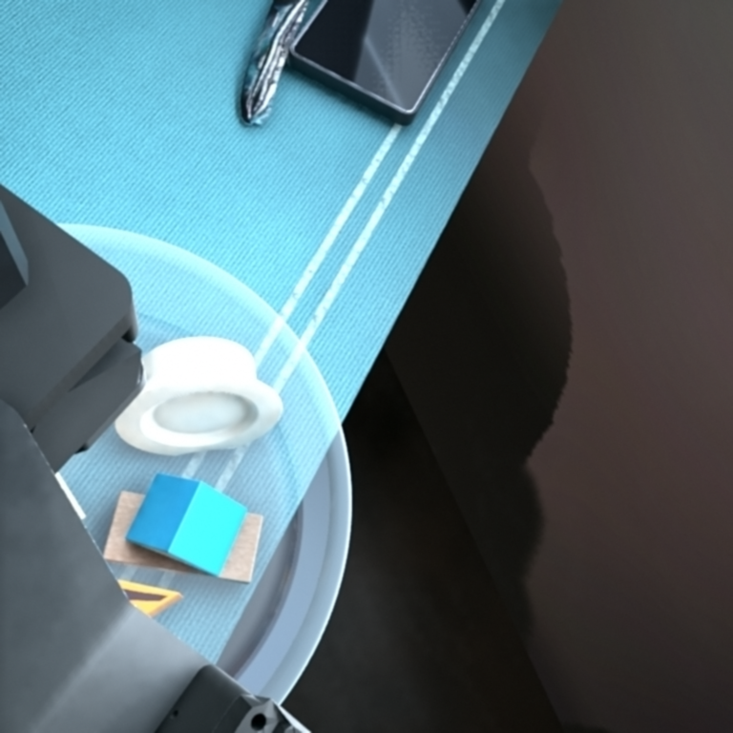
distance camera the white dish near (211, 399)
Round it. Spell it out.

twenty-nine centimetres

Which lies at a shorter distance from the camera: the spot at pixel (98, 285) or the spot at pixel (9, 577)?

the spot at pixel (9, 577)

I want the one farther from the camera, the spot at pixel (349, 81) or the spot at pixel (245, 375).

the spot at pixel (349, 81)

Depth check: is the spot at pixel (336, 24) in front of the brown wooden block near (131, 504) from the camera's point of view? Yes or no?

no

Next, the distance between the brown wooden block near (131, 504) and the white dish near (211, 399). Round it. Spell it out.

five centimetres

